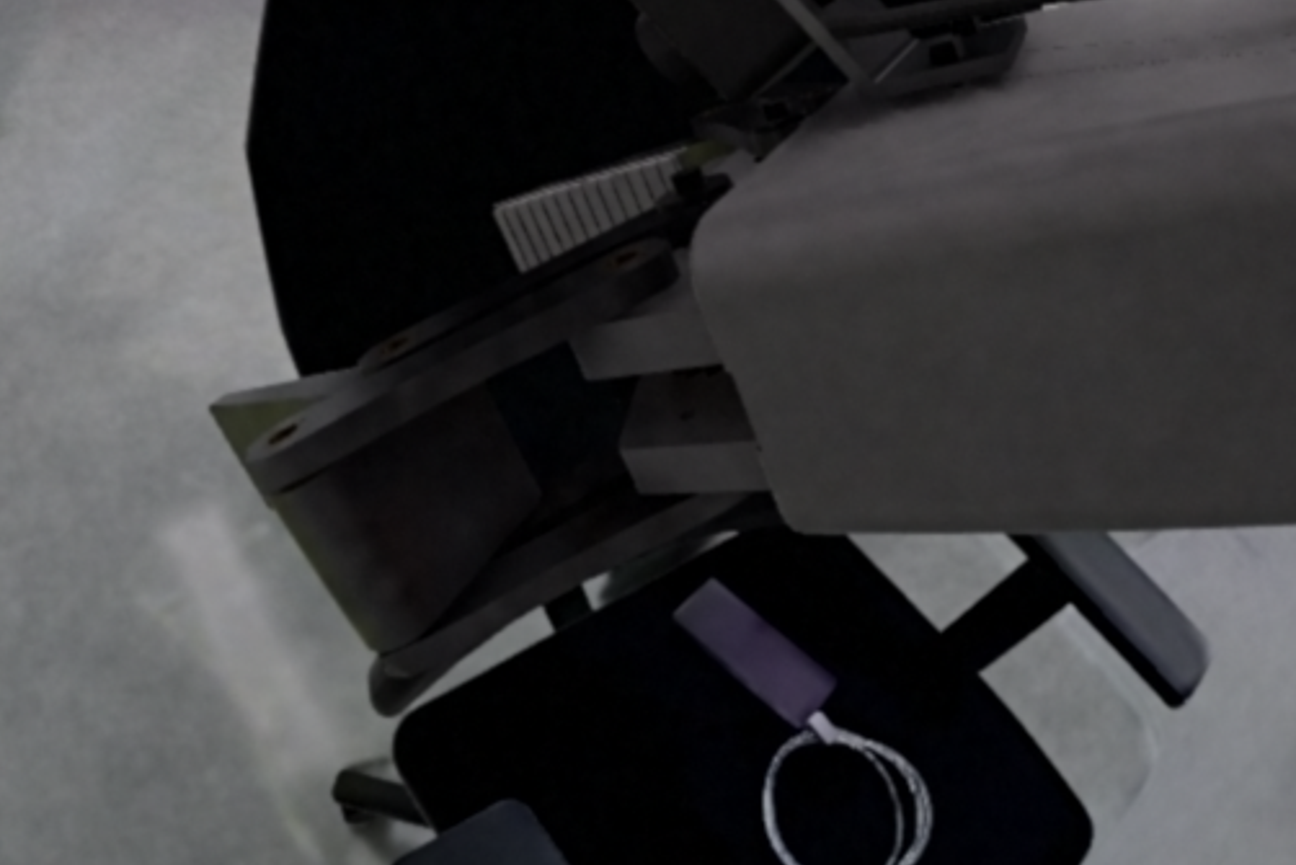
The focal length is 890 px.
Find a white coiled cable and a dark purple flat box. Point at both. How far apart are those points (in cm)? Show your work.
White coiled cable: at (822, 729), depth: about 71.1 cm
Dark purple flat box: at (737, 636), depth: about 76.2 cm
Difference across the image: about 10.0 cm
Depth difference = 76.2 - 71.1 = 5.1 cm
Total distance = sqrt(difference across the image^2 + depth difference^2) = sqrt(10.0^2 + 5.1^2) = 11.2 cm
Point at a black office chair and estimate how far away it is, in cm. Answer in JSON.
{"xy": [579, 752], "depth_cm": 66.6}
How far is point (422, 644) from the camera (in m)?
0.102
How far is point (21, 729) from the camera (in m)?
0.922
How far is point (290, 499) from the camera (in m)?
0.093
